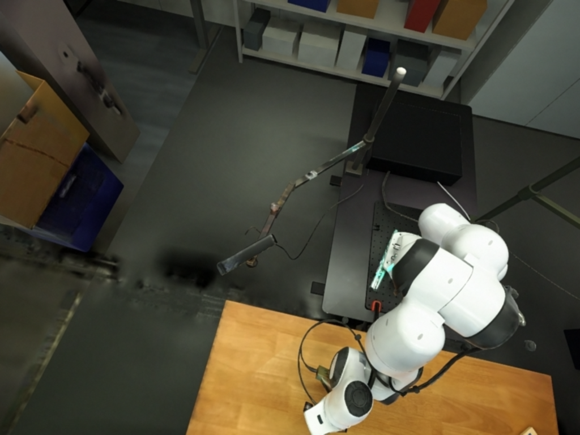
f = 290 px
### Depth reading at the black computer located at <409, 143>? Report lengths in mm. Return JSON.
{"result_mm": 1313}

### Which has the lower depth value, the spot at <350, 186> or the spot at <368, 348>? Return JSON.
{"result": "spot at <368, 348>"}

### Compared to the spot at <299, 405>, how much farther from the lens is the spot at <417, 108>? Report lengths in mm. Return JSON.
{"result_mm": 440}

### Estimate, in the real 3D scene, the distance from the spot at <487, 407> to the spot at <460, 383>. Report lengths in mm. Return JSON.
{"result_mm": 104}

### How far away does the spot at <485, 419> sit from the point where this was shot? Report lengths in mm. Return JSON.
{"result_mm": 982}

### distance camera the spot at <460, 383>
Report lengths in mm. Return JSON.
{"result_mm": 1021}

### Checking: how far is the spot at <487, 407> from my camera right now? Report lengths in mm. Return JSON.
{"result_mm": 997}

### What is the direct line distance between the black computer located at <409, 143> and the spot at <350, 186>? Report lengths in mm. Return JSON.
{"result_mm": 327}

